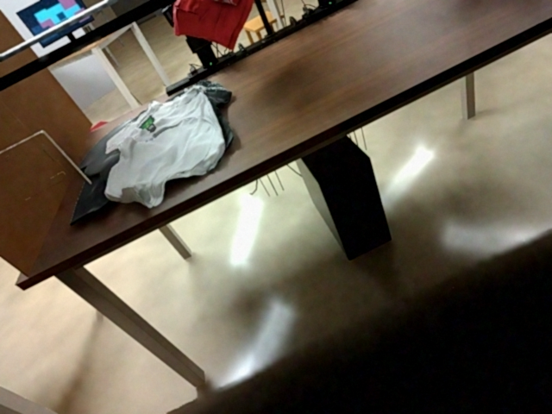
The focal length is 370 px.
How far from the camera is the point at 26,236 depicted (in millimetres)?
876

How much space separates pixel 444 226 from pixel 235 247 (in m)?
0.92

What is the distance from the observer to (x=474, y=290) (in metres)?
1.19

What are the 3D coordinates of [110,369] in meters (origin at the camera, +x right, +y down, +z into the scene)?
(-0.683, 0.672, 1.517)

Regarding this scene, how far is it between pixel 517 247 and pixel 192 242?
4.672ft

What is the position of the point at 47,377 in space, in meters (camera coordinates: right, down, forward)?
(-1.007, 0.752, 1.619)

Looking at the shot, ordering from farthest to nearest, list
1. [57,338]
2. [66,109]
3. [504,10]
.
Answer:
[57,338] → [66,109] → [504,10]

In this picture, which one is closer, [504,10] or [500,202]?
[504,10]

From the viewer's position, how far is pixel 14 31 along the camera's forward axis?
4.100ft

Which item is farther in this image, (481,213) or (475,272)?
(481,213)

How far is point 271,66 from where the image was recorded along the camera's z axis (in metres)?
1.22

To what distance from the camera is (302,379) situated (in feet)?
3.90

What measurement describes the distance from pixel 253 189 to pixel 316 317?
93.0 cm

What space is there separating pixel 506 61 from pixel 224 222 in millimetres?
1784

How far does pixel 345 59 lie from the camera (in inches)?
40.73

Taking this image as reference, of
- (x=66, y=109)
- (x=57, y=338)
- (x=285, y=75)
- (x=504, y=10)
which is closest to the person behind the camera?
(x=504, y=10)

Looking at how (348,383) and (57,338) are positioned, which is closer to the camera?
(348,383)

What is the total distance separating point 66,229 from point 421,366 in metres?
1.06

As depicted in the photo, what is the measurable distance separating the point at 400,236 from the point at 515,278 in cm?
40.5

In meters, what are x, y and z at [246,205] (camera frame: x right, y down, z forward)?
(-0.160, -0.007, 1.977)

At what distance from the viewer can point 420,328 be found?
116.5 centimetres

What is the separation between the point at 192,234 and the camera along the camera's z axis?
6.475ft

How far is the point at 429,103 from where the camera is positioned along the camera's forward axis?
2023 mm
